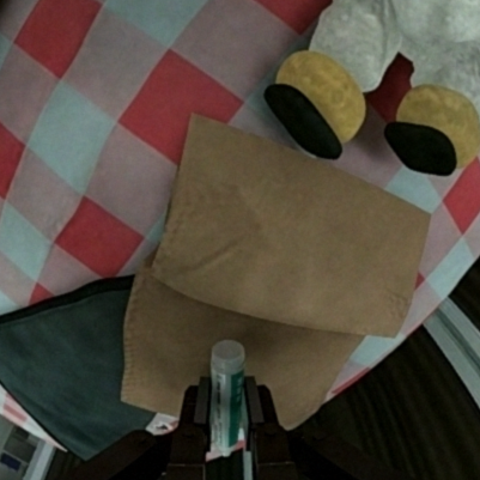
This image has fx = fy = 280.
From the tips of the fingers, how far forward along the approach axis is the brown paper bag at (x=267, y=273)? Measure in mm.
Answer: 11 millimeters.
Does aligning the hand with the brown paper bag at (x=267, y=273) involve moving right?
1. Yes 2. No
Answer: 1.
